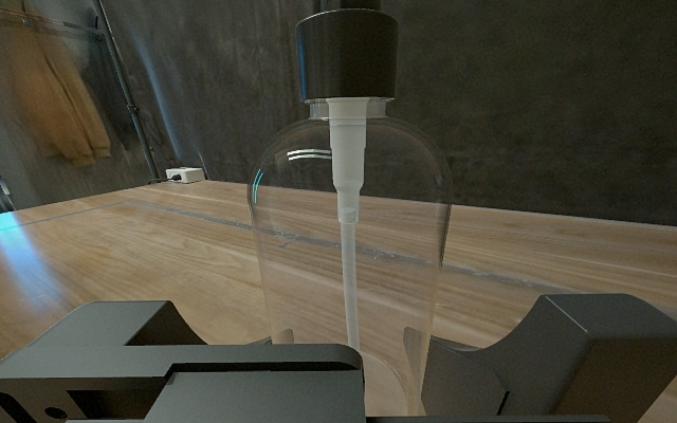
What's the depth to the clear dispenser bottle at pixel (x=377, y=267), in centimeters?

6.0 centimeters

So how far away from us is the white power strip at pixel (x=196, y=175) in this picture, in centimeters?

89.9 centimeters

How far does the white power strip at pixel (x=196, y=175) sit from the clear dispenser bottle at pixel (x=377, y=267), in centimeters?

101.2 centimeters

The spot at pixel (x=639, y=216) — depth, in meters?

0.395 meters

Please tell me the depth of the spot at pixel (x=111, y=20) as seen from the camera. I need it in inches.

33.8 inches

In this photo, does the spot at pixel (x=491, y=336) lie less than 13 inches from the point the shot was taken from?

yes

